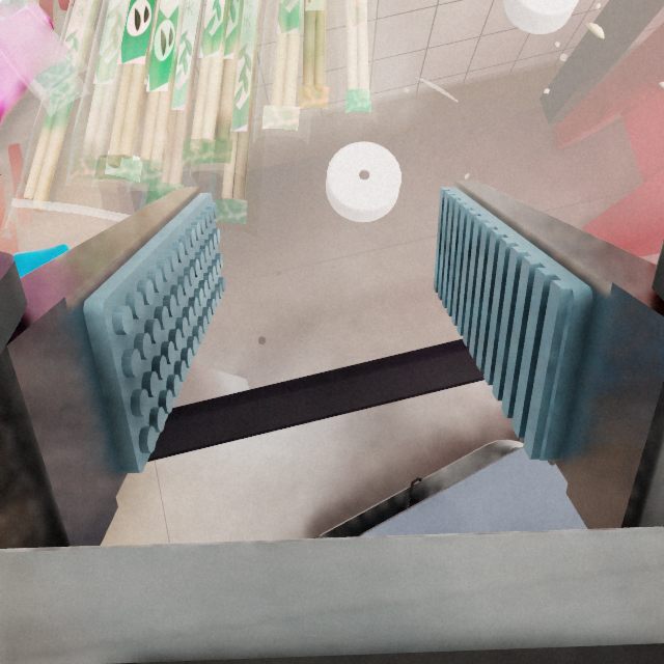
Say whether the wrapped chopsticks @ (288,93) is less than 0.07 meters from the pincer tips. (Y/N)
N

Align with the spot at pixel (378,380): left or right?
right

What is the fingertip distance to the spot at pixel (354,148)? Use metres.
0.112

What is the two-direction offset between the gripper axis and the spot at pixel (240,412)? Use metres.
left 0.032 / down 0.078

Identify whether the end effector should move up or down in the wrist image to point at the spot at pixel (378,380).
down

The white bottle cap @ (341,183) sideways from the fingers: how far? Use metres.
right 0.007

How much approach distance remains between the fingertips and the white bottle cap @ (341,183)? Use metres.
0.103

The spot at pixel (378,380): still ahead of the fingertips after they advance 0.027 meters in the direction they face? (Y/N)
Y

